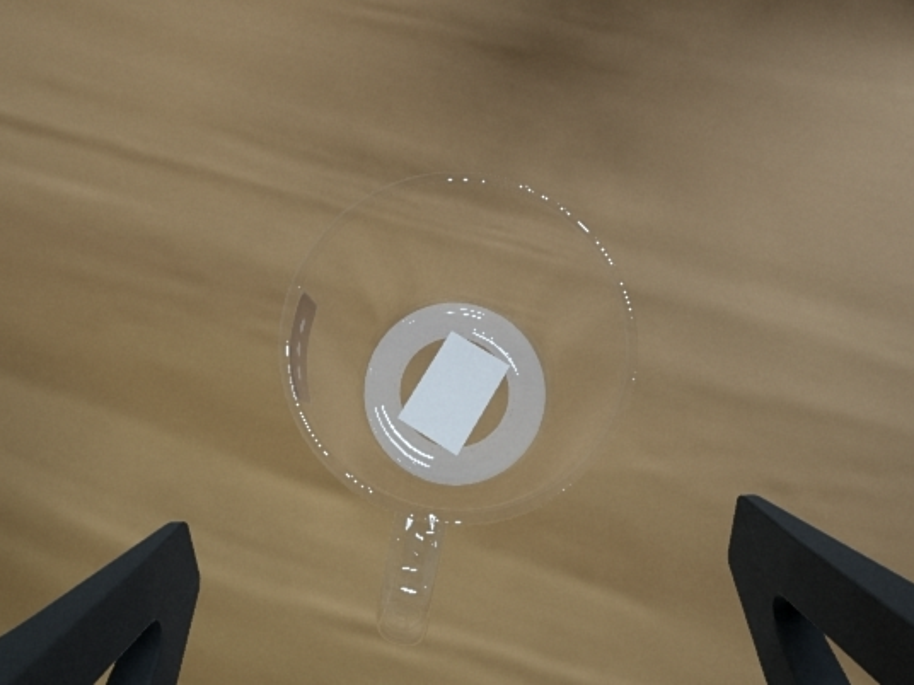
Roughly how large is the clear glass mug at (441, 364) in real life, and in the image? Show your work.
Physical size ≈ 7.5 cm
Endpoints: (333, 475), (582, 223)
Size in the image = √((582 - 333)² + (475 - 223)²) = 354 px
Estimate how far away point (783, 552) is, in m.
0.09
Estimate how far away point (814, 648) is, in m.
0.09
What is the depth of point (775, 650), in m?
0.10
